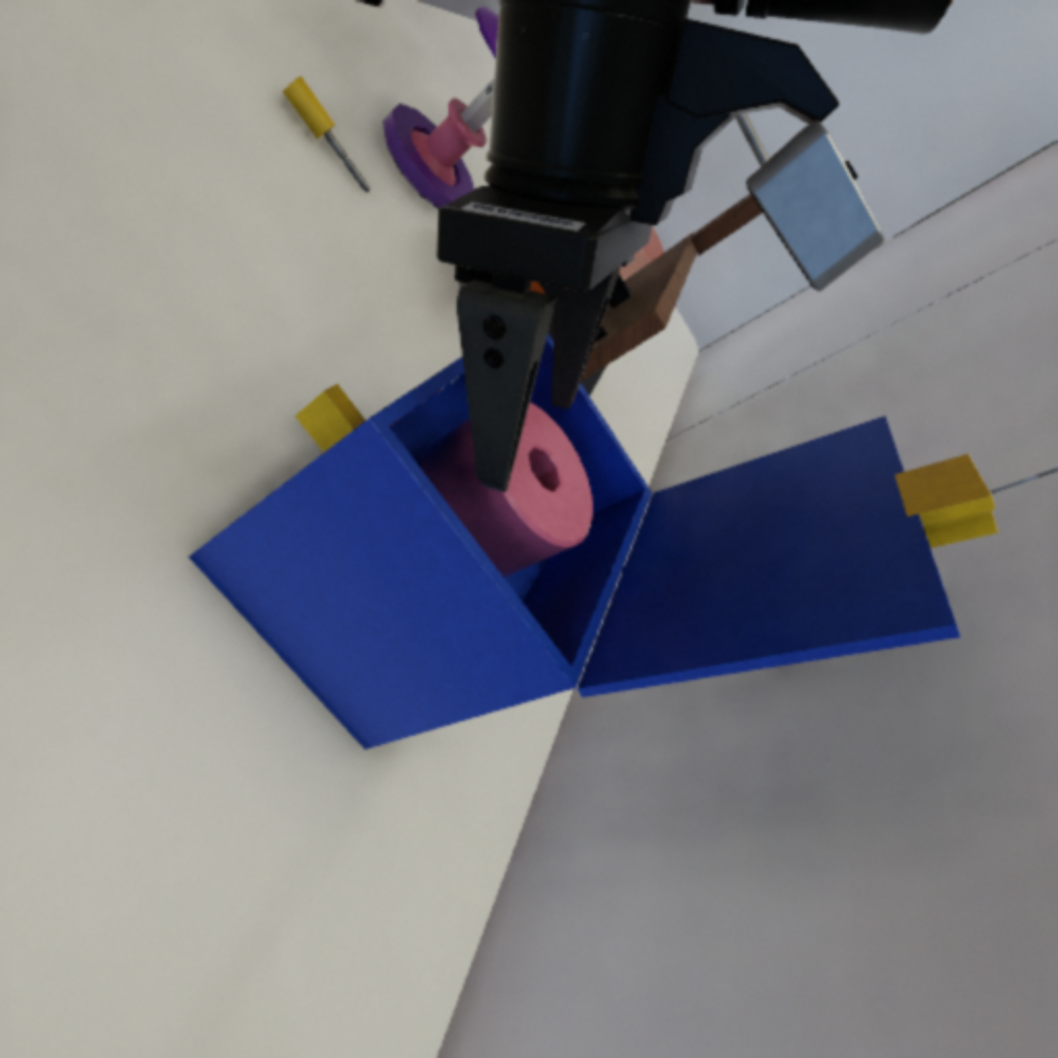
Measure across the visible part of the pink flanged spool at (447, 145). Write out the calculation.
True span ~ 5.0 cm
Opposite edges: (425, 164), (469, 128)
Span in the image = sqrt((469 - 425)**2 + (164 - 128)**2) = 57 px
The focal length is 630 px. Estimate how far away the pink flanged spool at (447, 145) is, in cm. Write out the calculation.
Distance = focal length * true span / span in the image = 630 * 5.0 / 57 = 55.3 cm
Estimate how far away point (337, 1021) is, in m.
0.254
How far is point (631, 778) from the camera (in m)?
0.364
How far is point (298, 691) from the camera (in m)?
0.295
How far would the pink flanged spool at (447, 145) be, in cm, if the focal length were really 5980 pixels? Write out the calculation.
Distance = focal length * true span / span in the image = 5980 * 5.0 / 57 = 524.6 cm
